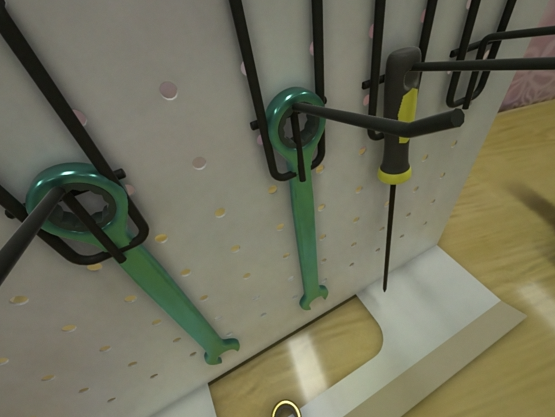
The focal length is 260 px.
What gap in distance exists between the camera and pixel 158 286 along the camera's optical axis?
11.4 cm

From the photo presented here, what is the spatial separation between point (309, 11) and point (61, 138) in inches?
3.27

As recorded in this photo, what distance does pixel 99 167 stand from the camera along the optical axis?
0.076m

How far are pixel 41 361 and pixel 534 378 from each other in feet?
1.025

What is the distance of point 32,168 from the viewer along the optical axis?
0.073 metres

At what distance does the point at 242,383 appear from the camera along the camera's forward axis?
0.206 meters

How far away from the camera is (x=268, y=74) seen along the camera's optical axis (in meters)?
0.087

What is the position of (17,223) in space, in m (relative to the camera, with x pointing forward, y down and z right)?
(0.079, 0.004, -0.080)

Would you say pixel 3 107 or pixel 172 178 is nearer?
pixel 3 107

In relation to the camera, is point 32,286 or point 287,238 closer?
point 32,286

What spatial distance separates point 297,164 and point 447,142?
0.381 ft

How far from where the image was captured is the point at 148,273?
0.349 feet

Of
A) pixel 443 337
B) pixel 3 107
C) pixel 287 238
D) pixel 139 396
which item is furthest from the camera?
pixel 443 337

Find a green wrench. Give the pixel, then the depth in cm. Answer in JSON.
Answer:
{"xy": [143, 260], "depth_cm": 10.1}

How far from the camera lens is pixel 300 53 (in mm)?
88

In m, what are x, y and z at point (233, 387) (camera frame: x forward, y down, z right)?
(0.205, 0.143, -0.035)

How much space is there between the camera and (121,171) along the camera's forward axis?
8.2cm
